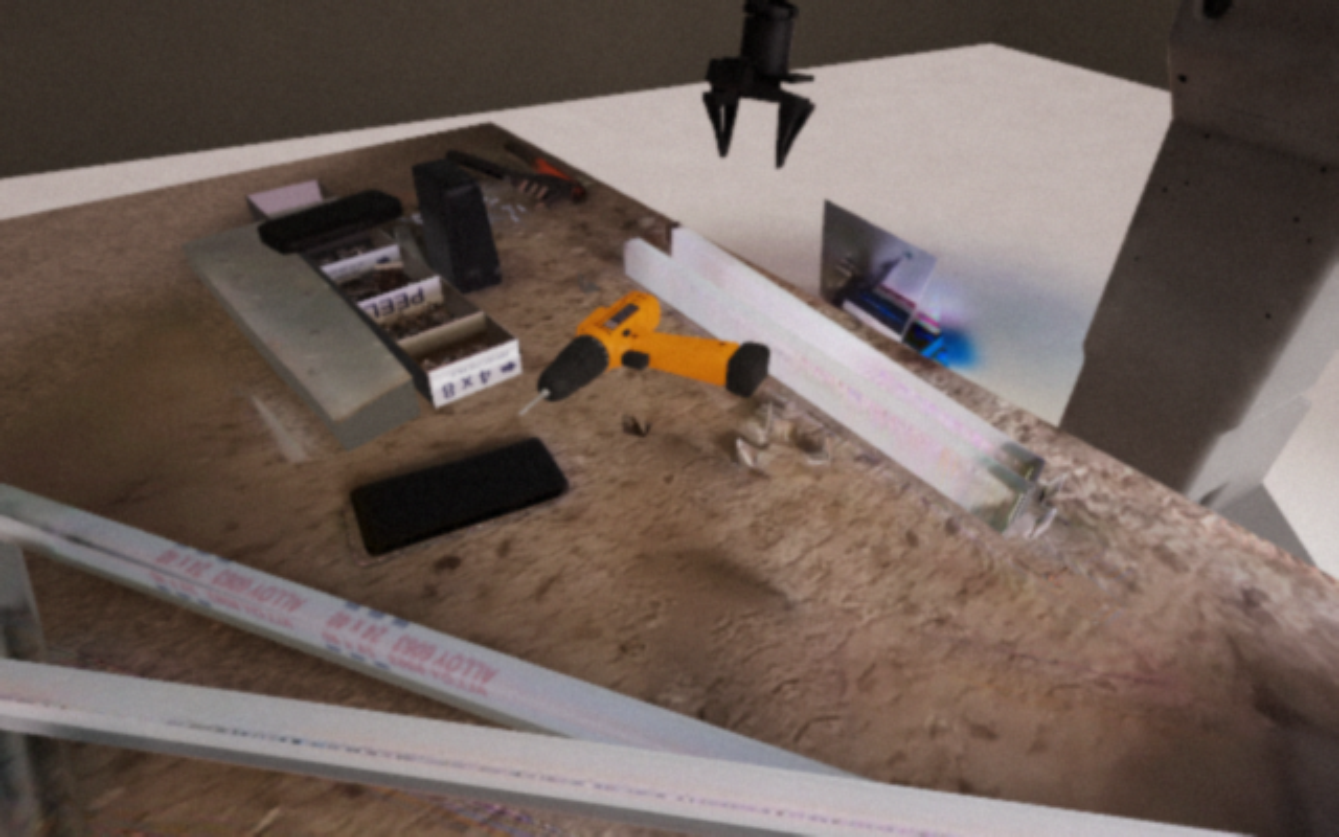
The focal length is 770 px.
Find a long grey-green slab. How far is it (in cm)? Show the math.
Pixel: (319, 348)
Endpoints: (265, 359), (338, 295)
Span in the image = sqrt((338 - 265)^2 + (359 - 295)^2) = 97 px
Physical span: about 10.1 cm
Distance = focal length * physical span / span in the image = 770 * 10.1 / 97 = 80.2 cm
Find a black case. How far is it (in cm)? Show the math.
Pixel: (381, 206)
Endpoints: (263, 243), (399, 200)
Span in the image = sqrt((399 - 263)^2 + (243 - 200)^2) = 143 px
Physical span: about 17.1 cm
Distance = focal length * physical span / span in the image = 770 * 17.1 / 143 = 92.1 cm
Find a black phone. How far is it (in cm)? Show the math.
Pixel: (526, 471)
Endpoints: (358, 524), (554, 461)
Span in the image = sqrt((554 - 358)^2 + (524 - 461)^2) = 206 px
Physical span: about 16.6 cm
Distance = focal length * physical span / span in the image = 770 * 16.6 / 206 = 62.0 cm
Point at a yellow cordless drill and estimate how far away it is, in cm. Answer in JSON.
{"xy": [706, 360], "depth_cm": 76.2}
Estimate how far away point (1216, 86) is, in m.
0.675
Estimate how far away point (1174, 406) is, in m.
0.831
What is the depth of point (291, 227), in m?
0.932
